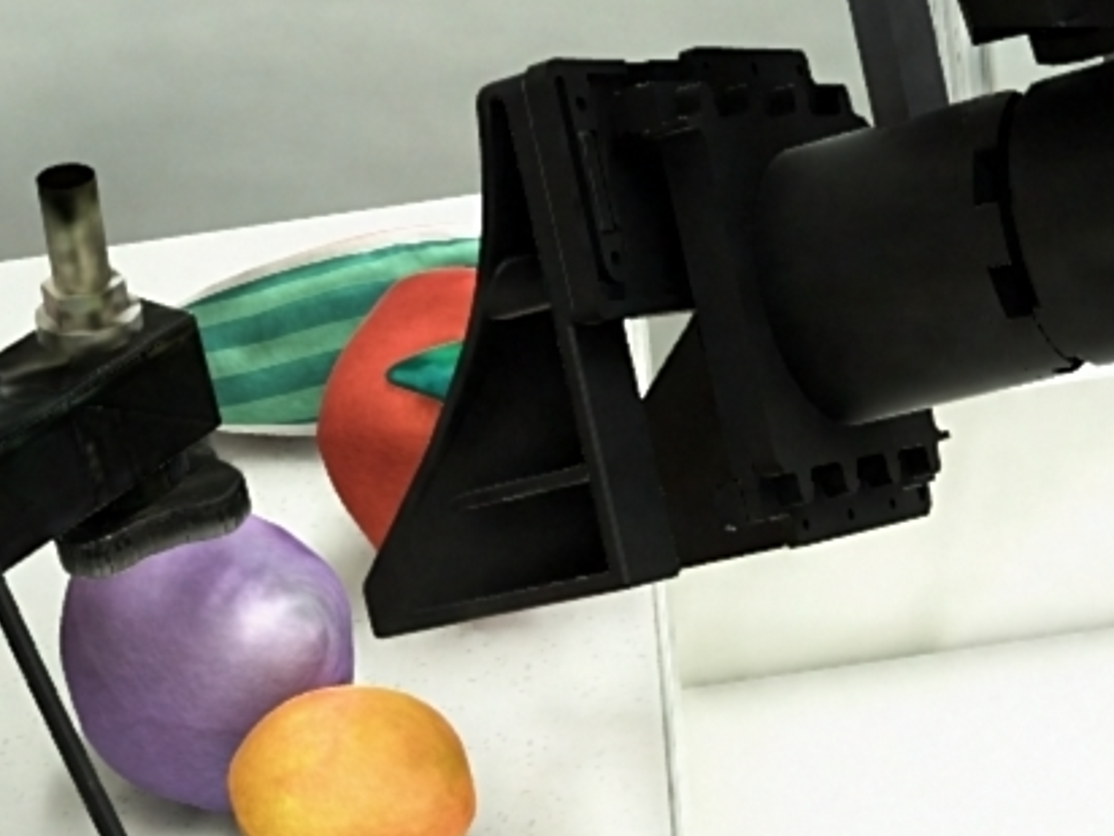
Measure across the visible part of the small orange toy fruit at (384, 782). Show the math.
Real size ≈ 5.2 cm
Endpoints: (238, 819), (467, 762)
Size in the image = √((467 − 238)² + (819 − 762)²) = 236 px
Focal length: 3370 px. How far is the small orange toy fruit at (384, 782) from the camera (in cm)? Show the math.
Distance from the camera = focal length × real size / size in the image = 3370 × 5.2 / 236 = 74.3 cm
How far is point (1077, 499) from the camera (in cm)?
105.7
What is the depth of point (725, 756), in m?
1.056
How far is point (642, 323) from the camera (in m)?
0.957
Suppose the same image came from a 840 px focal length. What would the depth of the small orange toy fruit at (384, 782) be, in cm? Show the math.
Distance from the camera = focal length × real size / size in the image = 840 × 5.2 / 236 = 18.5 cm
